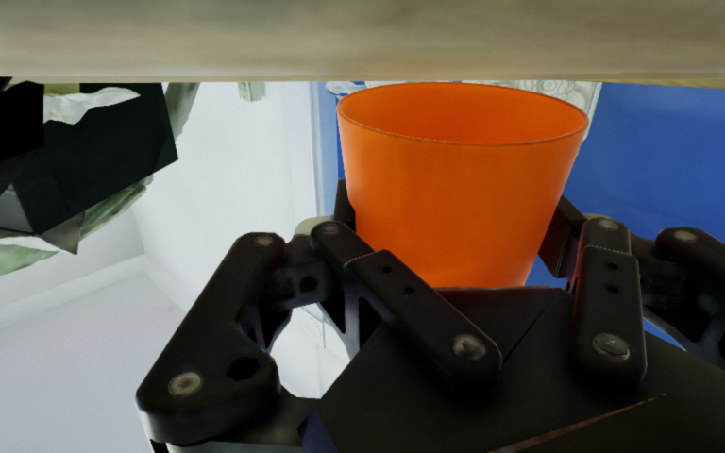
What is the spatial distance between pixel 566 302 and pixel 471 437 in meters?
0.044

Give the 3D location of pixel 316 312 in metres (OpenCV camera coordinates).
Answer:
(-0.167, 0.315, 1.535)

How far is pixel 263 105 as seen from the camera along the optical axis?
133.4 centimetres

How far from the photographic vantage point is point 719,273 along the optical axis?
10.3 cm

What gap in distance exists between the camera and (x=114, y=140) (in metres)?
0.467

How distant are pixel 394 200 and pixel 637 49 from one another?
0.086m

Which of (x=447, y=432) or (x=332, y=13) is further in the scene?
(x=447, y=432)

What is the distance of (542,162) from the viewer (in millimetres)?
106

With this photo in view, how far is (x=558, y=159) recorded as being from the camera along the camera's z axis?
109 mm

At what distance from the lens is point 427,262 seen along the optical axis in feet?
0.404

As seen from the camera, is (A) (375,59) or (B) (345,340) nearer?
(A) (375,59)

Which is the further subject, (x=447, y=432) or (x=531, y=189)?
(x=531, y=189)

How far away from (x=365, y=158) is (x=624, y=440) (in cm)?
9.0

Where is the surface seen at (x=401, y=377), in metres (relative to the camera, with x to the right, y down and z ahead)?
(0.007, 0.027, 0.076)

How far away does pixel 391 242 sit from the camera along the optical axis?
0.412 feet

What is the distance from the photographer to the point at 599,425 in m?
0.040

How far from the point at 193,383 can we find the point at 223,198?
5.920 ft
